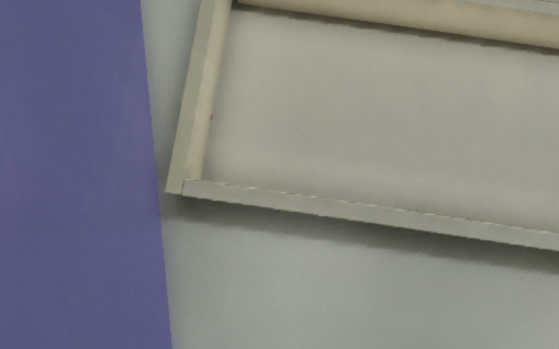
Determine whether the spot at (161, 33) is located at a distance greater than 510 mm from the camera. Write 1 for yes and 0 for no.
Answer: 0
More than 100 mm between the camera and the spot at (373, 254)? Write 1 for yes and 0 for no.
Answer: 1
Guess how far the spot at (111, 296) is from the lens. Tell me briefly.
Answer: The spot at (111, 296) sits about 205 mm away.
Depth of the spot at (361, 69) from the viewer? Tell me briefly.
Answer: 210 mm.
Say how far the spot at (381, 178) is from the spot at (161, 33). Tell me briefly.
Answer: About 112 mm.
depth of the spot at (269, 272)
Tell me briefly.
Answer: The depth is 204 mm.
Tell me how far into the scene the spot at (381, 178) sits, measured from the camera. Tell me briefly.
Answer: That's 204 mm.
